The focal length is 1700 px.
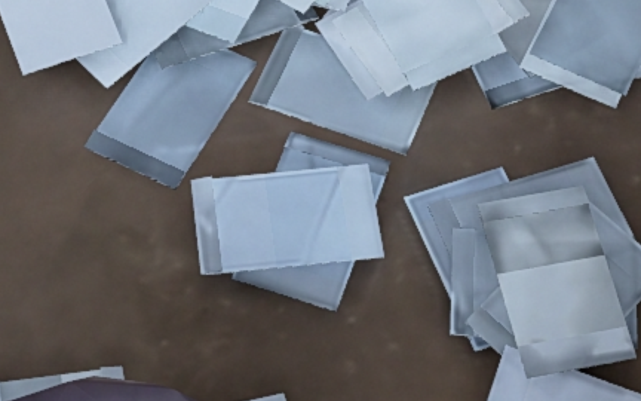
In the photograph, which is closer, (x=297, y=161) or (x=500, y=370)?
(x=500, y=370)

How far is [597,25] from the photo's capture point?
0.426 m

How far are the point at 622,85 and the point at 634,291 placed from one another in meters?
0.057

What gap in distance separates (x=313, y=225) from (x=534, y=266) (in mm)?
52

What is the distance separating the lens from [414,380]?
0.384 meters

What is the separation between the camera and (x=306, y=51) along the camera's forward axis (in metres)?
0.428

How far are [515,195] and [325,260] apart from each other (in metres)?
0.048

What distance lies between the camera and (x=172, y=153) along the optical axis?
1.349 ft

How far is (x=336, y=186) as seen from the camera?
15.88 inches

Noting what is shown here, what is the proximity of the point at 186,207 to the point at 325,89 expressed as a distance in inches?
1.88

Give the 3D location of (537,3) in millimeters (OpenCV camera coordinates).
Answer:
(55, -50, 431)

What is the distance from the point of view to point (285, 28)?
1.404 ft

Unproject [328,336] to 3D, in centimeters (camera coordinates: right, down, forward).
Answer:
(0.2, 3.1, 38.9)

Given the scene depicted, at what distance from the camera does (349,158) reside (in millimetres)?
409

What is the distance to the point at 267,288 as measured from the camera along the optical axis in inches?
15.40

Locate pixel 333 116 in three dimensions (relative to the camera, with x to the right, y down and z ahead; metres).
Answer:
(0.003, -0.021, 0.419)

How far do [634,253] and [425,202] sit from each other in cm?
5.0

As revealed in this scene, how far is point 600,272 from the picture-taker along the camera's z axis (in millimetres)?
388

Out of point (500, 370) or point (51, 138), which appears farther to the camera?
point (51, 138)

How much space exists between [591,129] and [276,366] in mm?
100
